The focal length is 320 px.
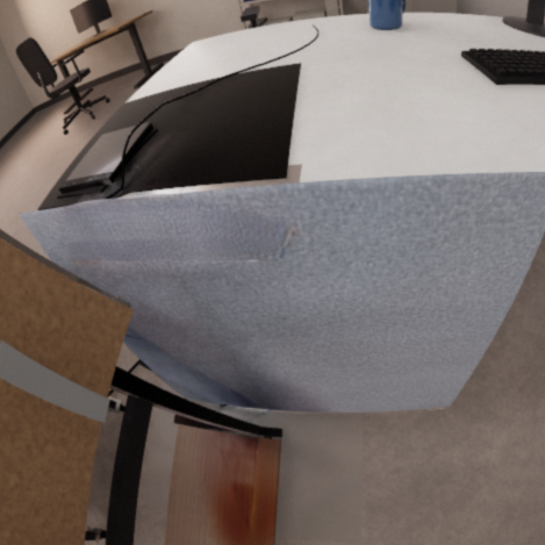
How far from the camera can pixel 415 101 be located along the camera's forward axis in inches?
13.57

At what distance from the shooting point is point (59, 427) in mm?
203

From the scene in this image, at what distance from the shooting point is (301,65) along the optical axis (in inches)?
19.14

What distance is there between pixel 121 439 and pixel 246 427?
1.380 ft

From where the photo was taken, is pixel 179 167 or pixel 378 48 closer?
pixel 179 167

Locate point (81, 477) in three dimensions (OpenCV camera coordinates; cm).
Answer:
(-16.8, 17.9, 21.0)

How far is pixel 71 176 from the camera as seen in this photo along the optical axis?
0.413m

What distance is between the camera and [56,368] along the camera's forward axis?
21.1 cm

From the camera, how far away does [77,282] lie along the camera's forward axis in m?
0.239

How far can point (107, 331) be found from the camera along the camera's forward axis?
27.2 centimetres

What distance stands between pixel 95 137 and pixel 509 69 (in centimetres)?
72.8

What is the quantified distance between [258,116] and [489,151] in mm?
293

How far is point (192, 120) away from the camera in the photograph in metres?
0.440

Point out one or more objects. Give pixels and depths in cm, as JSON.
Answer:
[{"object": "flat rectangular box", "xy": [101, 157], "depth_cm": 41.7}, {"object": "mug", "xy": [386, 18], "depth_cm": 51.5}, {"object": "desk mat", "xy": [230, 128], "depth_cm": 39.4}]

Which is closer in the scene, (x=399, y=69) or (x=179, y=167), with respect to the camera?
(x=179, y=167)

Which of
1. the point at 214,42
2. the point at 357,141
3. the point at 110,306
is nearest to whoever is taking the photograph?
the point at 110,306

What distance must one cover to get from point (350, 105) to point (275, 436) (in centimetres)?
80.2

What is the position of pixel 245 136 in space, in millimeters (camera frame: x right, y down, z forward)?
(-37, -164, 372)
